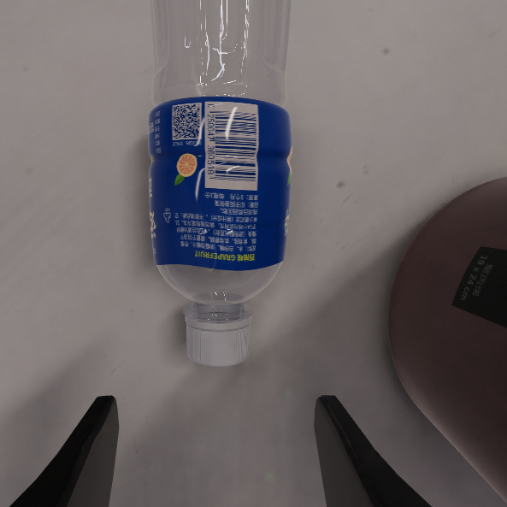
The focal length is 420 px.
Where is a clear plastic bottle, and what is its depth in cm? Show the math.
Pixel: (205, 151)
Edges: (148, 114), (288, 114)
Apparent span = 288 − 148 = 140 px
True span ≈ 5.9 cm
Depth = focal length × true span / apparent span = 420 × 5.9 / 140 = 17.7 cm
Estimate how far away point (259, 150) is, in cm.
16.6
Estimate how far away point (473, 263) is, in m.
0.175
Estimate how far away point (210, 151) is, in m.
0.163
